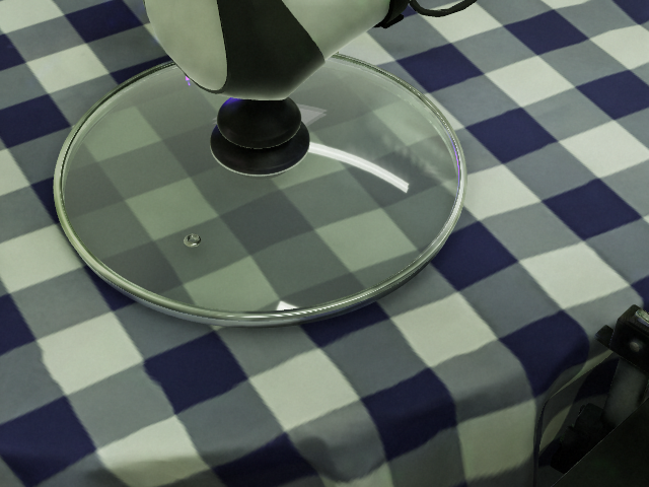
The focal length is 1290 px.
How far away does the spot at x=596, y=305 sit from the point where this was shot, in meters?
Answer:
0.717 m or so.
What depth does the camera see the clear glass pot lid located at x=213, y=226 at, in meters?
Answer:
I'd estimate 0.724 m.
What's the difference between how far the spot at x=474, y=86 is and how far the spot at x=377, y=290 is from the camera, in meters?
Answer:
About 0.149 m further away.
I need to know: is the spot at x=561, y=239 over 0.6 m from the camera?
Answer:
yes
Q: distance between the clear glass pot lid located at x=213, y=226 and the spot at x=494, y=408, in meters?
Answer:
Estimated: 0.184 m.
